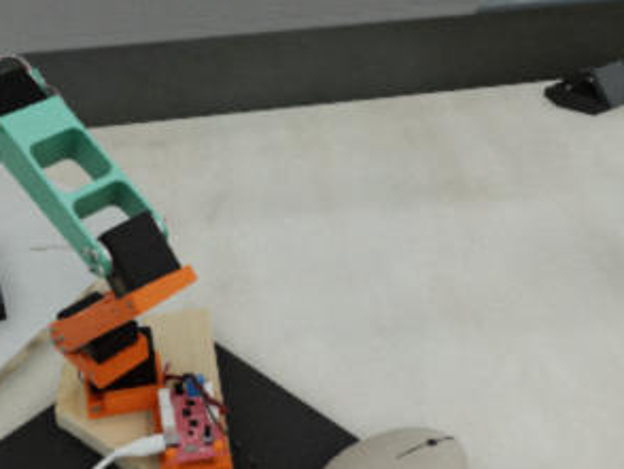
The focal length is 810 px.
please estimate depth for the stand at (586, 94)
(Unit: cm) Roughly 100.3 centimetres.
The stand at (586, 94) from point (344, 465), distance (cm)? Roughly 66.2 centimetres.
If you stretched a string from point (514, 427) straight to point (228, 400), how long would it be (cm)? Roughly 19.7 centimetres.
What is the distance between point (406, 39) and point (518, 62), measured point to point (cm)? Roughly 16.0 centimetres.
